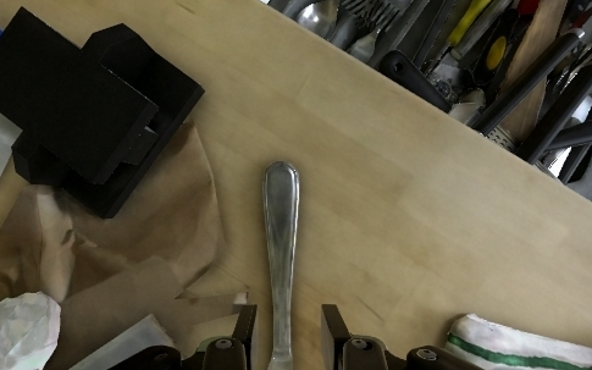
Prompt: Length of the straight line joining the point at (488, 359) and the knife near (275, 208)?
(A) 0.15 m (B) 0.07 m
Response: A

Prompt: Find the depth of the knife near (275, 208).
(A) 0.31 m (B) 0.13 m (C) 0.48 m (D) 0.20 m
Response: D

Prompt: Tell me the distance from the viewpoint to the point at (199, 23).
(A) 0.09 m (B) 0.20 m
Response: B

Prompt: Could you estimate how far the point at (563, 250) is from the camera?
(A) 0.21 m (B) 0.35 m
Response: A

